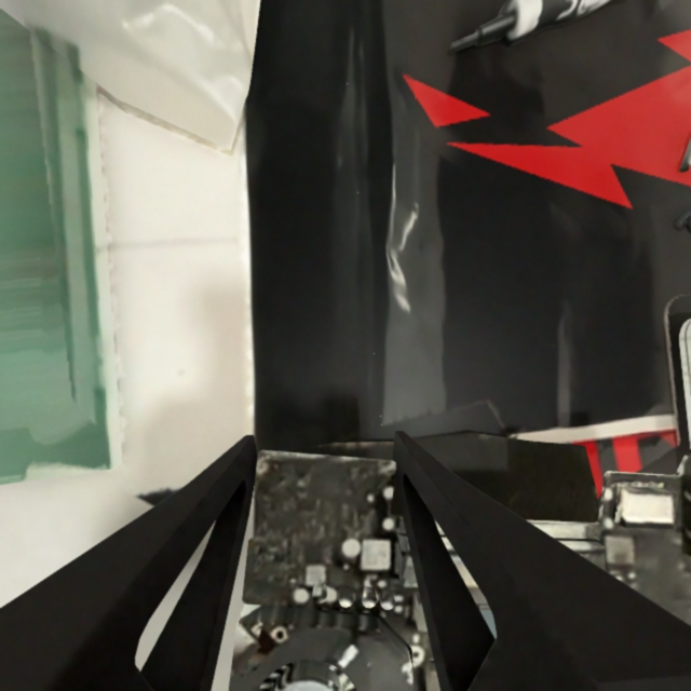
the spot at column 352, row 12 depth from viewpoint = 6 inches.
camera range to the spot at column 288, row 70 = 6 inches.
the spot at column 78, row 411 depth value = 5 inches.
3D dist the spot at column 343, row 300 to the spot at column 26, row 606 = 5 inches.
